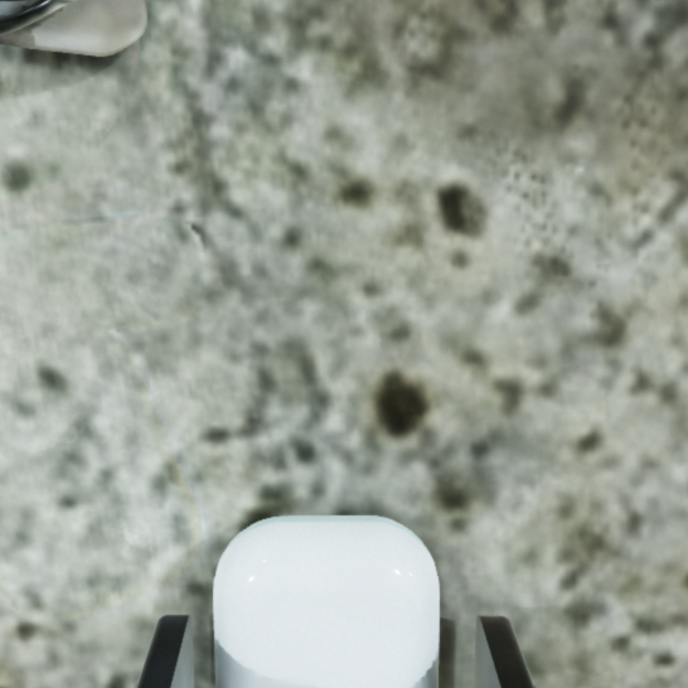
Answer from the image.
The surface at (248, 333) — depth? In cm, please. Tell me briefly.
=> Around 17.4 centimetres.
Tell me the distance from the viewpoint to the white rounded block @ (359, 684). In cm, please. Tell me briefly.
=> It's 16.6 centimetres away.
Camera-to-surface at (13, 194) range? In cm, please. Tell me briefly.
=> I'd estimate 16.8 centimetres.
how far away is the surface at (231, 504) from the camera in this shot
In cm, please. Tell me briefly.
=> About 18.2 centimetres from the camera.
